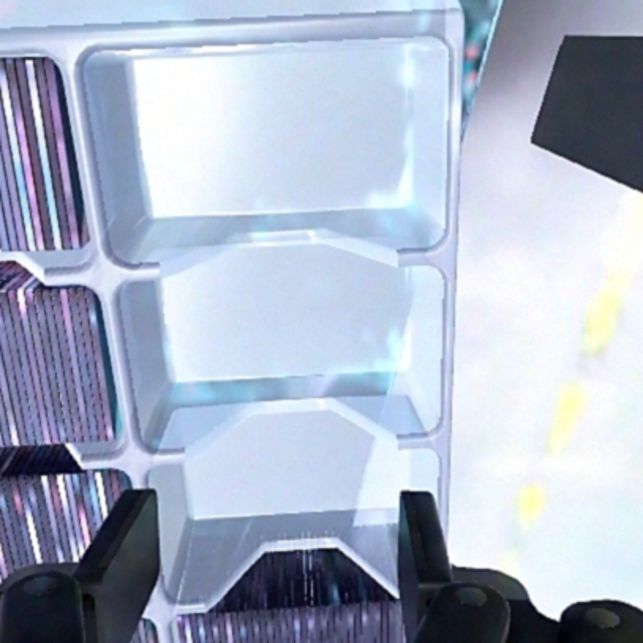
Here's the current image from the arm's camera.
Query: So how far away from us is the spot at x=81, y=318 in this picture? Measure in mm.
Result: 204
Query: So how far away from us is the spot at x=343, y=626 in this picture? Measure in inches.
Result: 9.8
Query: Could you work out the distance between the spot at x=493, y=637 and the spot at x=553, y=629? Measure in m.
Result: 0.015
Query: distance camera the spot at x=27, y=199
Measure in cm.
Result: 19.2
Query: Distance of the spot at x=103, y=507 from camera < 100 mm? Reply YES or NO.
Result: NO
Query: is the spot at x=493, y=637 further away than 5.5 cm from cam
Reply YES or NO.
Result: YES
